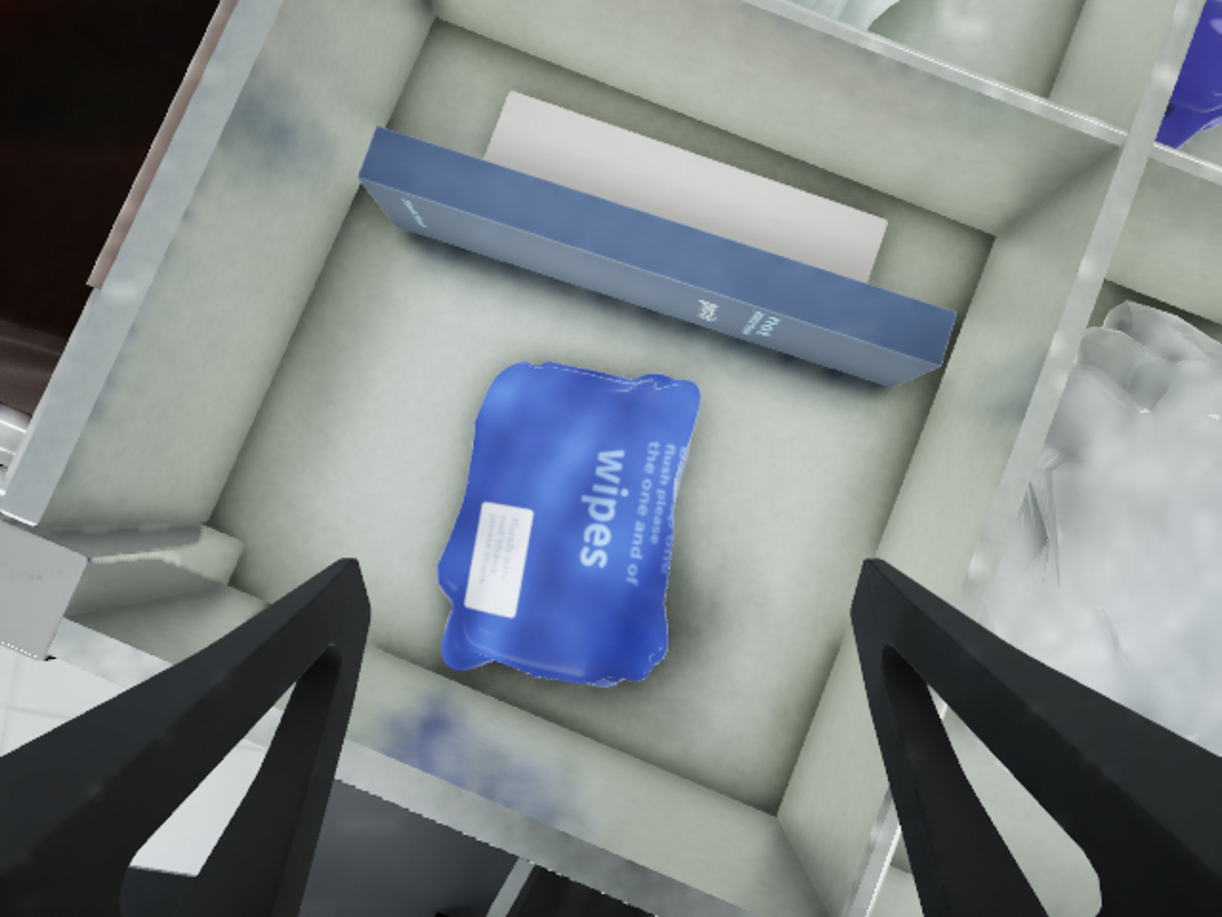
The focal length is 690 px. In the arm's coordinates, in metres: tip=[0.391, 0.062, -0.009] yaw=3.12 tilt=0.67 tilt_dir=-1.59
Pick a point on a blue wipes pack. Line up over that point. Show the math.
Blue wipes pack: pixel (526, 600)
Spot straight below the gripper: (611, 552)
Offset right in the image ≈ -0.028 m
Offset up in the image ≈ -0.016 m
Image right, in the arm's axes = (cos(yaw), sin(yaw)) = (cos(3.12), sin(3.12)) = (-1.000, 0.022)
Image up, in the arm's axes = (-sin(yaw), cos(yaw)) = (-0.022, -1.000)
Move = offset right · image right + offset up · image up = -0.028 · (-1.000, 0.022) + (-0.016) · (-0.022, -1.000) = (0.028, 0.015) m
Goal = tip + move = (0.391, 0.062) + (0.028, 0.015) = (0.419, 0.077) m
Length of the move = √(0.028² + 0.015²) = 0.032 m
Lined up before moving (within 0.02 m)? 0.032 ≥ 0.02, so no
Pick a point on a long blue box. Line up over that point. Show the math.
Long blue box: pixel (751, 306)
Spot straight below the gripper: (611, 552)
Offset right in the image ≈ 0.042 m
Offset up in the image ≈ 0.074 m
Image right, in the arm's axes = (cos(yaw), sin(yaw)) = (cos(3.12), sin(3.12)) = (-1.000, 0.022)
Image up, in the arm's axes = (-sin(yaw), cos(yaw)) = (-0.022, -1.000)
Move = offset right · image right + offset up · image up = 0.042 · (-1.000, 0.022) + 0.074 · (-0.022, -1.000) = (-0.044, -0.073) m
Goal = tip + move = (0.391, 0.062) + (-0.044, -0.073) = (0.347, -0.011) m
Length of the move = √((-0.044)² + (-0.073)²) = 0.085 m
Lined up before moving (within 0.02 m)? 0.085 ≥ 0.02, so no
